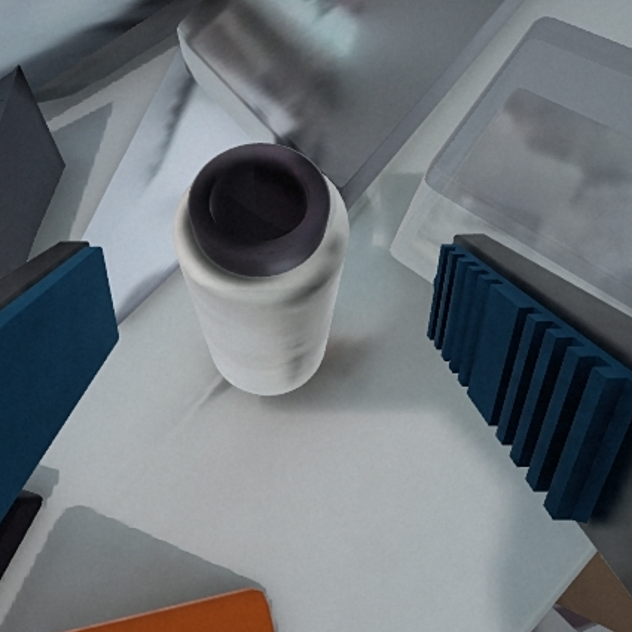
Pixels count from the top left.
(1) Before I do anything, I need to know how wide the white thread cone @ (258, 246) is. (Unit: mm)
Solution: Approx. 41 mm
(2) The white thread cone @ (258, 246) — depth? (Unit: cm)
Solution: Approx. 8.8 cm
